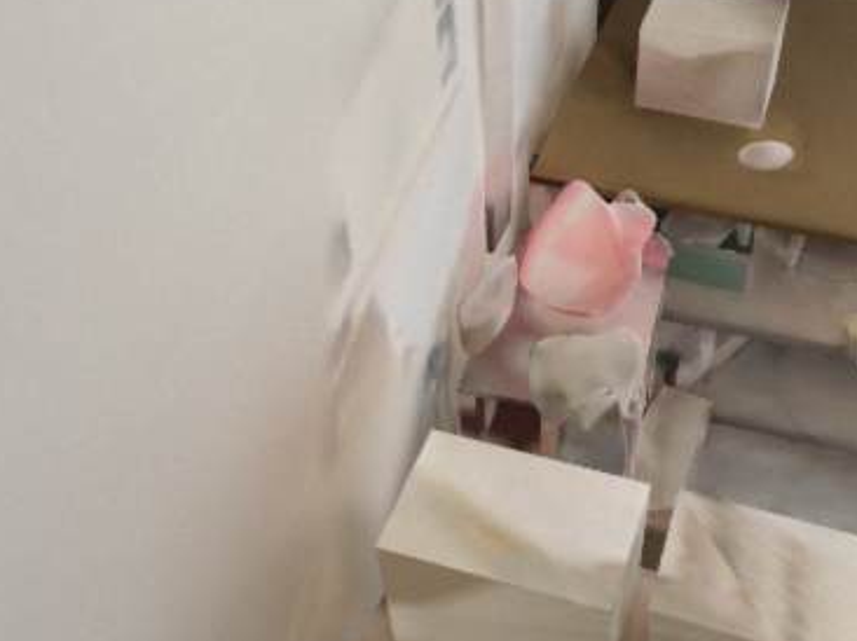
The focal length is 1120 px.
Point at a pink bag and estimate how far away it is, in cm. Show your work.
Pixel: (579, 263)
Edges: (530, 231), (641, 274)
Span in pixels = sqrt((641 - 530)^2 + (274 - 231)^2) = 119 px
True span ≈ 24.7 cm
Depth = focal length * true span / span in pixels = 1120 * 24.7 / 119 = 232.5 cm
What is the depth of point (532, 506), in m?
1.557
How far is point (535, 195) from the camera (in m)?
2.562
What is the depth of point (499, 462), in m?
1.604
